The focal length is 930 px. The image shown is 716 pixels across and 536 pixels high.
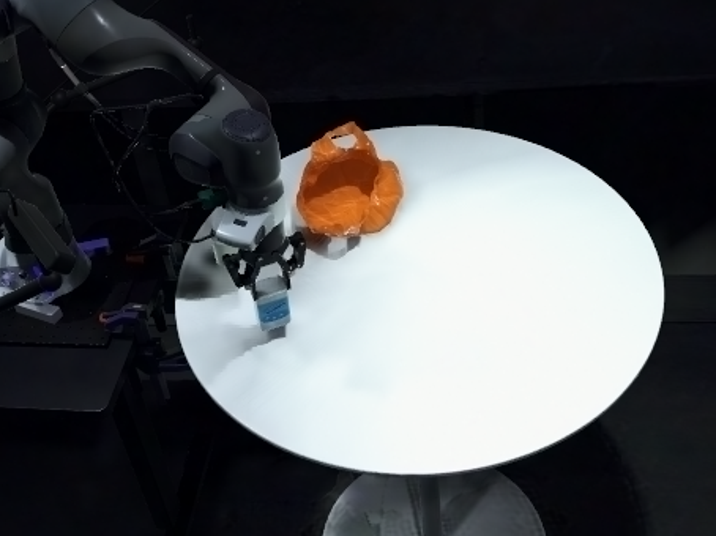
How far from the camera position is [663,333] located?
297.1 centimetres

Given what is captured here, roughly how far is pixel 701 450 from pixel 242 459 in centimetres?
130.0

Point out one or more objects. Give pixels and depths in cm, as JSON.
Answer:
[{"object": "orange plastic bag", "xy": [365, 191], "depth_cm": 193.1}]

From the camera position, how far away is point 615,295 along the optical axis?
5.485ft

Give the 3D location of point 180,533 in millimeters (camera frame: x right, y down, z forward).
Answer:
(-454, 680, 2394)

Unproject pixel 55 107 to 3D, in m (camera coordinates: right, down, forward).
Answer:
(-0.701, -0.371, 2.135)

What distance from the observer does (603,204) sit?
1846 millimetres

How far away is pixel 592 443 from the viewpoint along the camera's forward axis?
269.0 centimetres

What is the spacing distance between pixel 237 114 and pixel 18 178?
1.740ft

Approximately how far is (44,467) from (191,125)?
1763 millimetres

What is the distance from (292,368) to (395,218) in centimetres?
41.7

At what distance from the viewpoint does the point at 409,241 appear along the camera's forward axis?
71.41 inches

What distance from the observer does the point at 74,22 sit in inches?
52.54

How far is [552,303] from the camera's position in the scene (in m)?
1.670

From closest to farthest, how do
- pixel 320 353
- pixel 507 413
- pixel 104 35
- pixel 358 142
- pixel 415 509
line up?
pixel 104 35 → pixel 507 413 → pixel 320 353 → pixel 358 142 → pixel 415 509

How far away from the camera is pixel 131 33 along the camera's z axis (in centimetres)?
136.9

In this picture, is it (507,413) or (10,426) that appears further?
(10,426)

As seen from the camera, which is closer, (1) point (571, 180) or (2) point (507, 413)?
(2) point (507, 413)
